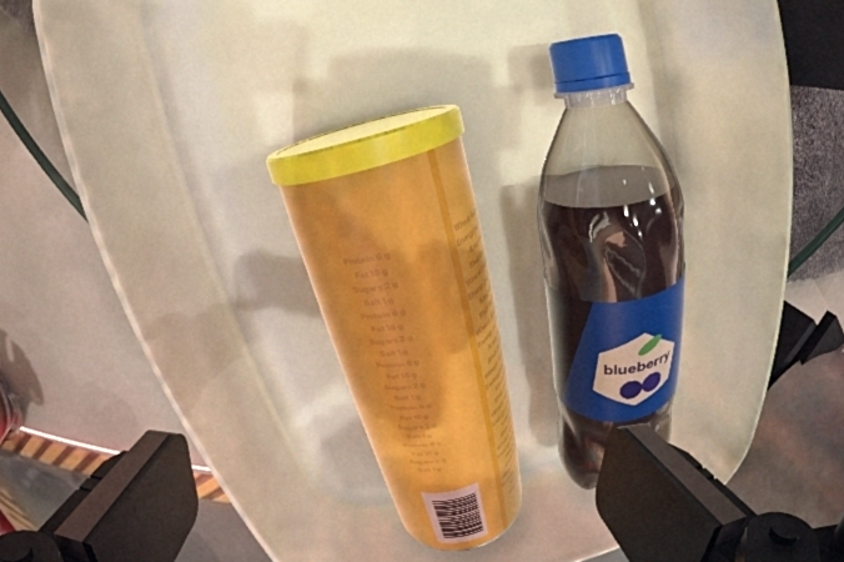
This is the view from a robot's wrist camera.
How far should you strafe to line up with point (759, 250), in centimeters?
16.1 right
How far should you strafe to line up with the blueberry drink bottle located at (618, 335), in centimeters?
8.9 right
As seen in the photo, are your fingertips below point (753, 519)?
no
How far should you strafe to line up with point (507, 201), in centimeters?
5.5 right
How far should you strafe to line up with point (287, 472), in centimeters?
5.4 left
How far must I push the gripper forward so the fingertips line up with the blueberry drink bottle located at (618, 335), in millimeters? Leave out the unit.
75
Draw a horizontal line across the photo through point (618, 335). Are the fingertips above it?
no
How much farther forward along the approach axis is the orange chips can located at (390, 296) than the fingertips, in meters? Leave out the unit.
0.062
